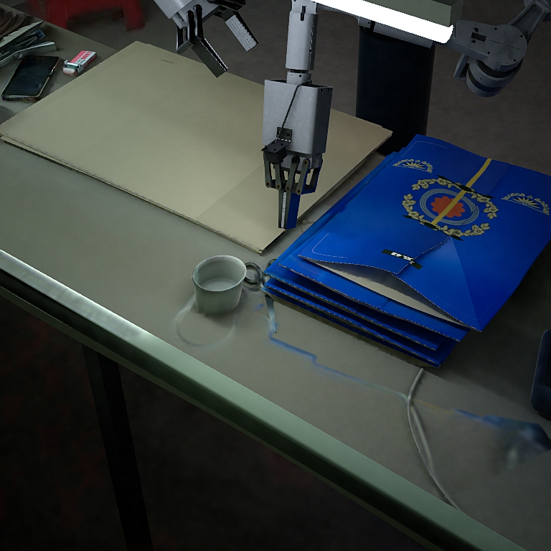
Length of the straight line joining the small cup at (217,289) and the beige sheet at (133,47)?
0.77 m

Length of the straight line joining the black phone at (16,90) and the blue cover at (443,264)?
0.95 m

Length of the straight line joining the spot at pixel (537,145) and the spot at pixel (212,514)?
1.64 m

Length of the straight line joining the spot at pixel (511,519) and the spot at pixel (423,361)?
0.26 m

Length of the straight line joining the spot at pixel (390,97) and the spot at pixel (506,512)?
1.02 m

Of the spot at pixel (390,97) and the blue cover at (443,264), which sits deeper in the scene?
The spot at pixel (390,97)

